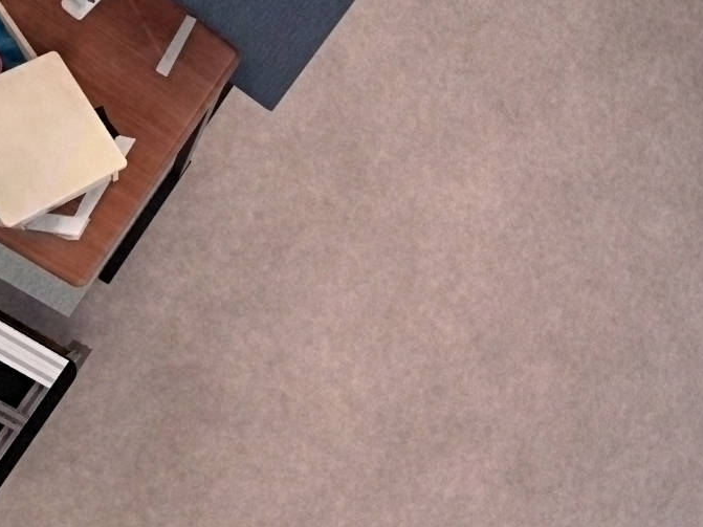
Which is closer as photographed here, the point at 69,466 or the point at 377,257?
the point at 69,466

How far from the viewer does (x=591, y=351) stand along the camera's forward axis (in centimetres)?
186.5

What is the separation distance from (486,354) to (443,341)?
148 mm

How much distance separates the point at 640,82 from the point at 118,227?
187.7 cm

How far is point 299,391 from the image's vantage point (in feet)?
4.91

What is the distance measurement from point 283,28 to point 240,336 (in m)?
0.88

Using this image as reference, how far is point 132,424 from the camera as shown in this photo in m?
1.34

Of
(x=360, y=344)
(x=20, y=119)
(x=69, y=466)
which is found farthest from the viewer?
(x=360, y=344)

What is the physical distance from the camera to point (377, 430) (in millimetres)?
1571

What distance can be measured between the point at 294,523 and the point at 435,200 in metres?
0.96

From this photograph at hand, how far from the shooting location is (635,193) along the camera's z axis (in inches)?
78.18

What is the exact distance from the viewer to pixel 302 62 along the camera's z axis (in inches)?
30.94

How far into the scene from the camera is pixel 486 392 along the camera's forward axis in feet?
5.61

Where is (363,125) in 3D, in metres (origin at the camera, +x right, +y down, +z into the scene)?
(0.029, -0.378, 1.635)

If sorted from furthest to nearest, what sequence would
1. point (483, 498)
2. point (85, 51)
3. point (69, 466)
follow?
point (483, 498), point (69, 466), point (85, 51)

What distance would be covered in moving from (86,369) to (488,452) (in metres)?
1.12

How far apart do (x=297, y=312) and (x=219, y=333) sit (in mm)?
209

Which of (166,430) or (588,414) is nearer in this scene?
(166,430)

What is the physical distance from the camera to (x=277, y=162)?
1531mm

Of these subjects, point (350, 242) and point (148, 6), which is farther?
point (350, 242)

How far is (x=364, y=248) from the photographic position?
1.60 meters

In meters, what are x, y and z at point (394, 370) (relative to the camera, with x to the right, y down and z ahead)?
(0.117, 0.296, 1.605)

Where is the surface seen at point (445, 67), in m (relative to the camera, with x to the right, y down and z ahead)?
(0.271, -0.566, 1.752)
